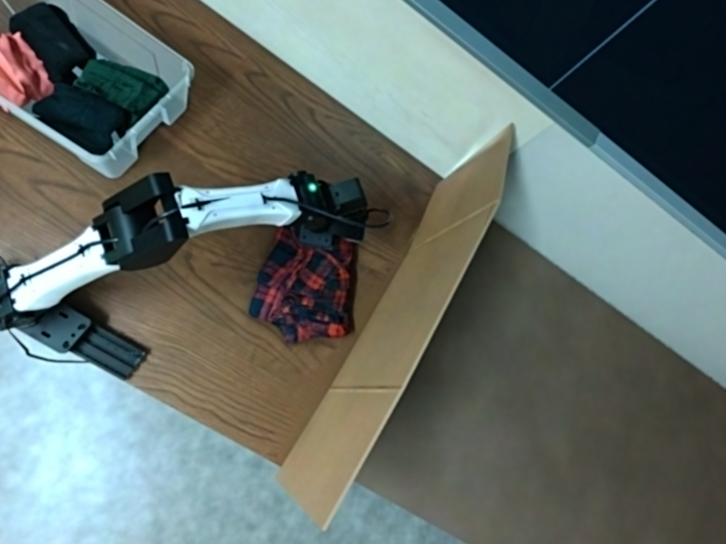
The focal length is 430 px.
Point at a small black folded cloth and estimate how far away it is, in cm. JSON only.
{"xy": [54, 53], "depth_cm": 83.3}
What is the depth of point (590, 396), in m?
1.192
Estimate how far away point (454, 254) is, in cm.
82.0
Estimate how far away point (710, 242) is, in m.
0.929
